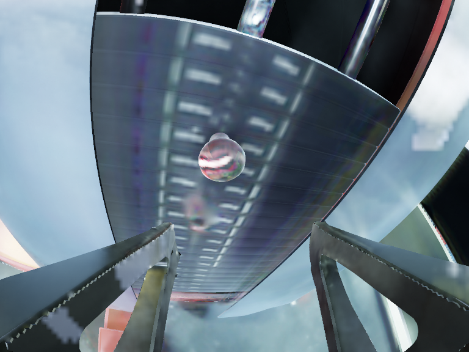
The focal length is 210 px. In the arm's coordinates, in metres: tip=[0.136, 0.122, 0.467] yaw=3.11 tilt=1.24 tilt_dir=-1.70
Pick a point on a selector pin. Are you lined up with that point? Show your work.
Selector pin: pixel (228, 164)
Spot straight below the gripper: (178, 336)
Offset right in the image ≈ -0.006 m, ignoring height (the point only appears right of the landing spot because of the viewpoint)
Offset up in the image ≈ 0.050 m
Image right, in the arm's axes = (cos(yaw), sin(yaw)) = (cos(3.11), sin(3.11)) = (-1.000, 0.032)
Image up, in the arm's axes = (-sin(yaw), cos(yaw)) = (-0.032, -1.000)
Move = offset right × image right + offset up × image up = -0.006 × (-1.000, 0.032) + 0.050 × (-0.032, -1.000) = (0.004, -0.050) m
Goal = tip + move = (0.136, 0.122) + (0.004, -0.050) = (0.140, 0.072) m
Length of the move = √(0.004² + (-0.050)²) = 0.050 m
Lined up (within 0.02 m)? 0.050 ≥ 0.02, so no
